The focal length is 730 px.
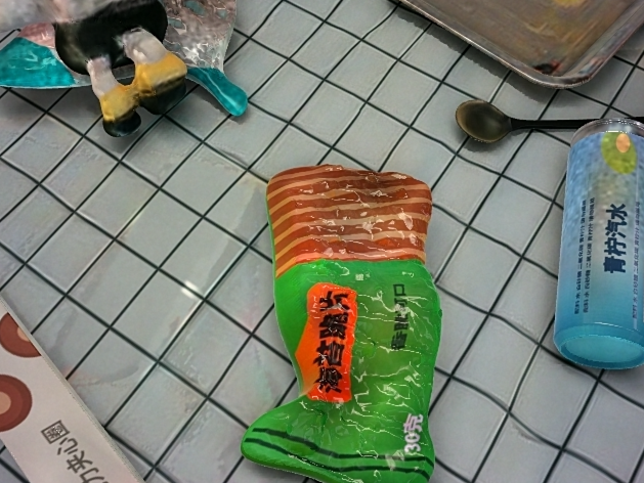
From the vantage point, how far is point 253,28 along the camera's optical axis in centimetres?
56.1

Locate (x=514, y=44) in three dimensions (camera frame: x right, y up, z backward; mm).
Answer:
(143, 147, -546)

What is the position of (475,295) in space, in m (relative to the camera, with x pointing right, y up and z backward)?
(0.095, -0.033, -0.453)

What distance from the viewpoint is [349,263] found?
16.25 inches

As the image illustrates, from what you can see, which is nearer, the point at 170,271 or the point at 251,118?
the point at 170,271

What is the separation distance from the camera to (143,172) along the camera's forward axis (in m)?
0.498

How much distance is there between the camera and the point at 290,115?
1.704ft

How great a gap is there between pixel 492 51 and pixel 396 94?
0.074m

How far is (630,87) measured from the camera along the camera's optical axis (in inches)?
20.90

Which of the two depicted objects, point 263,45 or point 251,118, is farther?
point 263,45

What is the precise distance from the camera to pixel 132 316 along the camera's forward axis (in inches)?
17.63

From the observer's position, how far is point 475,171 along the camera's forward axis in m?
0.495

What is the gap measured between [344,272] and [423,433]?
9.6cm

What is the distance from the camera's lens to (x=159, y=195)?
1.604ft

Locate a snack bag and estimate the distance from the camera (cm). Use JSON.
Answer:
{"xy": [350, 294], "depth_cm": 39.9}

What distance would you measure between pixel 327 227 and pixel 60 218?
183 millimetres

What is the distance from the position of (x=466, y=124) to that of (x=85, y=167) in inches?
10.32

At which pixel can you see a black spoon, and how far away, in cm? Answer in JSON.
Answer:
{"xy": [474, 113], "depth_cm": 51.1}

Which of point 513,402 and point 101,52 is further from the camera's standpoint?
point 101,52
